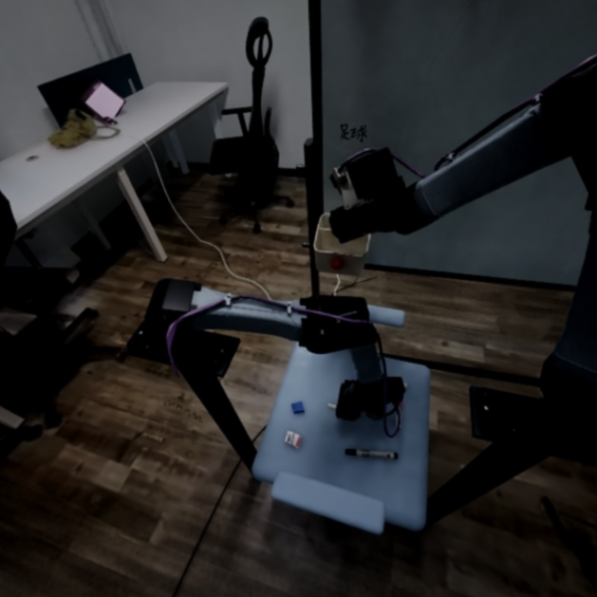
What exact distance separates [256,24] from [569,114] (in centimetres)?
208.0

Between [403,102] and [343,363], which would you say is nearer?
[403,102]

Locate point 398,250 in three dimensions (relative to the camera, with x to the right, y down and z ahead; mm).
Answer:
(253, -122, 810)

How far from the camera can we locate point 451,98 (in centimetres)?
55.1

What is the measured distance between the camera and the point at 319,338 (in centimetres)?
54.6

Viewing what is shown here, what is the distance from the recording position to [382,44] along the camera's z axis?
52.0 centimetres

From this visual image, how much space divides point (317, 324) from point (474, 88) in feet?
1.551

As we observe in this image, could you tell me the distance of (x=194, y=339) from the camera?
598mm

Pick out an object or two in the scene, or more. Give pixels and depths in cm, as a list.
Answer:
- olive cloth bag (68,136): 185.2 cm

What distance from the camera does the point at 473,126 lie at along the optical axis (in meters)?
0.575

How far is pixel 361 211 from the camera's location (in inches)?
21.80

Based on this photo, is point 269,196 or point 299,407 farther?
point 269,196

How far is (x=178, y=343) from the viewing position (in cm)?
56.2

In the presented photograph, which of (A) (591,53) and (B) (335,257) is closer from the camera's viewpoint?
(A) (591,53)

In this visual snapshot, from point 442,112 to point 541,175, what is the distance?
0.229 meters

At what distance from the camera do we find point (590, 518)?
1066mm

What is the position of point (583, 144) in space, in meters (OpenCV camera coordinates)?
(0.224, -0.121, 0.252)

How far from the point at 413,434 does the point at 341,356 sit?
32.0 cm
